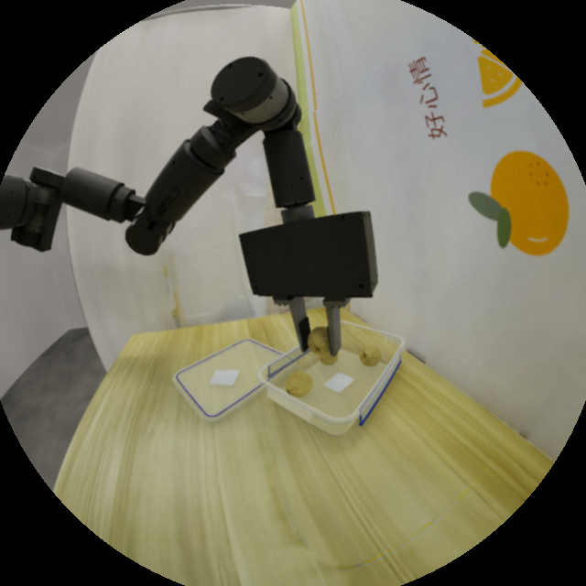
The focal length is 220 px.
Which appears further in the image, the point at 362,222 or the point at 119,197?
the point at 119,197

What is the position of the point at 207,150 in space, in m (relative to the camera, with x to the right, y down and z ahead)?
(-0.089, -0.148, 0.177)

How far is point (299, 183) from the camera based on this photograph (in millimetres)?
204

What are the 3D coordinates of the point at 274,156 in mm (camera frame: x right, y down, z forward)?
(-20, -145, 196)

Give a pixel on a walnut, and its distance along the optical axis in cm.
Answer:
(372, 352), 32.3 cm

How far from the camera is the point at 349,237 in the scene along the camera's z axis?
193 mm

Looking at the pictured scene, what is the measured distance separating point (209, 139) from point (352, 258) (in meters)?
0.196

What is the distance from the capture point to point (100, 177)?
0.226 meters

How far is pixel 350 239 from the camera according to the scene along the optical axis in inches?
7.62

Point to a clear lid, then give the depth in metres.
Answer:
[233, 382], 0.313 metres

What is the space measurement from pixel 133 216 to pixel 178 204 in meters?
0.165

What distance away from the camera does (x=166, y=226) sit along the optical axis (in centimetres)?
26.2

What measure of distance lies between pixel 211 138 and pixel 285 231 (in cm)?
13.7

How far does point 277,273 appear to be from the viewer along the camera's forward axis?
0.251m

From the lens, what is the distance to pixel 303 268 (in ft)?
0.759

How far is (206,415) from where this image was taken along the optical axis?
241mm

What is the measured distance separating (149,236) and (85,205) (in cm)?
15.7

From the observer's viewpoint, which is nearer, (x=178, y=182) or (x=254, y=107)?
(x=254, y=107)

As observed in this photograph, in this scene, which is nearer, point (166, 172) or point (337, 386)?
point (166, 172)
